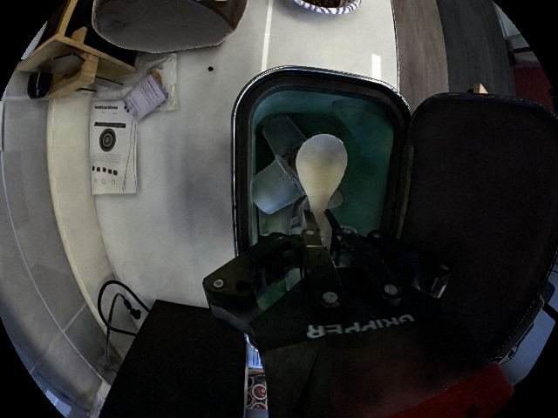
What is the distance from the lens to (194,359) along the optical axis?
27.4 cm

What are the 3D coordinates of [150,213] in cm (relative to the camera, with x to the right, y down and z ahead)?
(-24.0, 0.9, 33.3)

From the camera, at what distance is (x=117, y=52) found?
200mm

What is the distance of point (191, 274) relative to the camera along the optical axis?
1.240 ft

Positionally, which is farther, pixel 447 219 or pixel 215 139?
pixel 215 139

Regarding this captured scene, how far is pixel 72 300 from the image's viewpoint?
23.4cm

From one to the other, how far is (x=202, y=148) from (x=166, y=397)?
0.41m

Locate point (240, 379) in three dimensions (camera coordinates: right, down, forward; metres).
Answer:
(-0.064, 0.280, 0.253)

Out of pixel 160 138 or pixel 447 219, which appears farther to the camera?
pixel 160 138

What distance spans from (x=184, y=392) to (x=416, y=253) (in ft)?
1.19

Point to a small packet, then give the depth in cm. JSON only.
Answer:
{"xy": [153, 91], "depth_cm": 25.8}

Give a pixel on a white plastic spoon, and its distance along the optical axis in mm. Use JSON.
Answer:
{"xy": [329, 165], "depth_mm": 146}

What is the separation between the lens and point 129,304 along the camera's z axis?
13.26 inches

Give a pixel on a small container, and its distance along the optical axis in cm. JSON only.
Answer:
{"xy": [272, 181], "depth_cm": 19.1}

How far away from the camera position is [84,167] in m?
0.27

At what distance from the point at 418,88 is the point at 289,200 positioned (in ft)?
5.05

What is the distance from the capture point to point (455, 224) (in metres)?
0.09

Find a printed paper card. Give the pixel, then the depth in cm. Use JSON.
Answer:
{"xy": [113, 145], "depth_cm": 28.1}

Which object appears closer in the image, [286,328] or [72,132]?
[286,328]

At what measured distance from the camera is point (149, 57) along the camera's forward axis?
244 mm

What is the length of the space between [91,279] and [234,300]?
44.5cm
